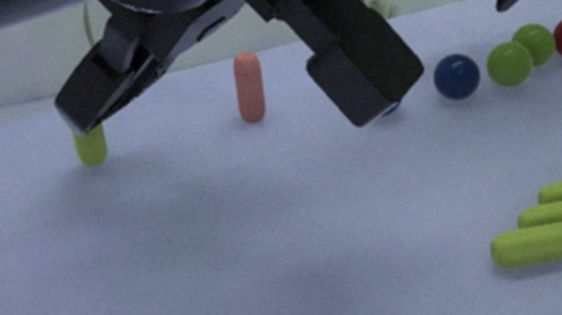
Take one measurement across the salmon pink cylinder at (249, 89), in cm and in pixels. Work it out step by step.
Physical size ≈ 5.2 cm
Edge pixels: (245, 52), (254, 123)
Apparent size = √((254 - 245)² + (123 - 52)²) = 72 px
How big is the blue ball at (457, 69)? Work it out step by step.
Physical size ≈ 3.4 cm
Edge pixels: (457, 53), (457, 100)
Apparent size = 100 - 53 = 47 px
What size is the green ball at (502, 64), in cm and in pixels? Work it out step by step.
Physical size ≈ 3.4 cm
Edge pixels: (485, 64), (532, 64)
Apparent size = 532 - 485 = 47 px
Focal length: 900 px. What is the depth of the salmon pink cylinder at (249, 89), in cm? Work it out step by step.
Depth = focal length × physical size / apparent size = 900 × 5.2 / 72 = 65.0 cm
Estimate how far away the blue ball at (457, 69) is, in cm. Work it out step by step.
Depth = focal length × physical size / apparent size = 900 × 3.4 / 47 = 65.1 cm
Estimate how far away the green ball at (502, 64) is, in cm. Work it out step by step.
Depth = focal length × physical size / apparent size = 900 × 3.4 / 47 = 65.1 cm
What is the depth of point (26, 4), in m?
0.245
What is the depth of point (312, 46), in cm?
45.7
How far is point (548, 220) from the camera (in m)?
0.508
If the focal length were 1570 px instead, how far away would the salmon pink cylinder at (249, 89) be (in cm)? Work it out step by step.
Depth = focal length × physical size / apparent size = 1570 × 5.2 / 72 = 113.4 cm
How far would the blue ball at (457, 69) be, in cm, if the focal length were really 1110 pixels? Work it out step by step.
Depth = focal length × physical size / apparent size = 1110 × 3.4 / 47 = 80.3 cm
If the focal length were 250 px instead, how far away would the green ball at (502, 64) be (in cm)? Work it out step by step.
Depth = focal length × physical size / apparent size = 250 × 3.4 / 47 = 18.1 cm
